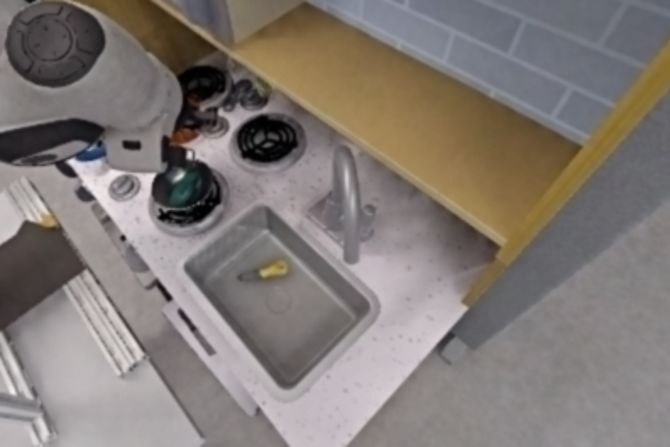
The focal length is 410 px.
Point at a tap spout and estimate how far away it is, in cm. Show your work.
Position in the image: (344, 190)
Opposite edges: (342, 144), (351, 264)
Apparent size = √((351 − 342)² + (264 − 144)²) = 120 px
Physical size ≈ 13.0 cm
Depth = focal length × physical size ÷ apparent size = 410 × 13.0 ÷ 120 = 44.4 cm
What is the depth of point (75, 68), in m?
0.307
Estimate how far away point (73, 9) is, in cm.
31.1
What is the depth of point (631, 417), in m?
0.952
